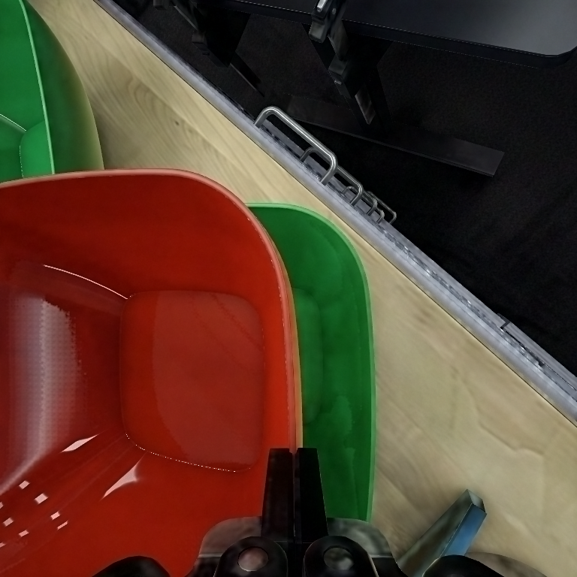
point (x=273, y=438) depth estimate: 17.7 cm
distance between point (x=197, y=469) and point (x=80, y=457): 7.5 cm
point (x=197, y=469) range from camera: 20.8 cm
point (x=80, y=457) camera distance: 21.7 cm
deeper of point (x=465, y=255) and point (x=233, y=116): point (x=465, y=255)
